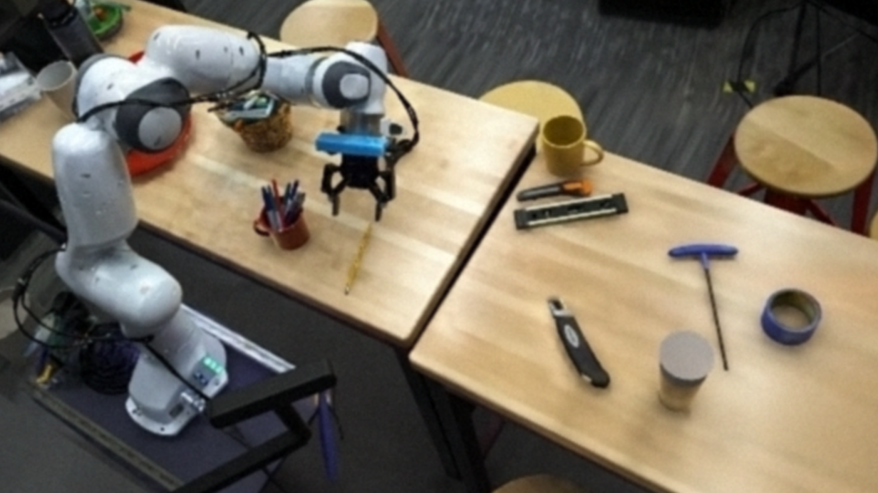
Prompt: Checking: how far is the yellow mug at pixel x=563, y=128 from my camera right now?
[A] 1.10 m
[B] 1.62 m
[C] 3.55 m
[D] 2.40 m
Response: B

Prompt: Could a parallel gripper set to 0.2 m close around the yellow mug at pixel x=563, y=128?
[A] No
[B] Yes
Response: B

Prompt: Nearer to camera: the blue tape roll at pixel x=808, y=302, or the small spirit level at pixel x=583, y=208?
[A] the small spirit level
[B] the blue tape roll
Response: B

Prompt: Measure the straight-line distance from the blue tape roll at pixel x=808, y=302 to the yellow mug at pixel x=563, y=128.
[A] 0.56 m
[B] 0.26 m
Response: A

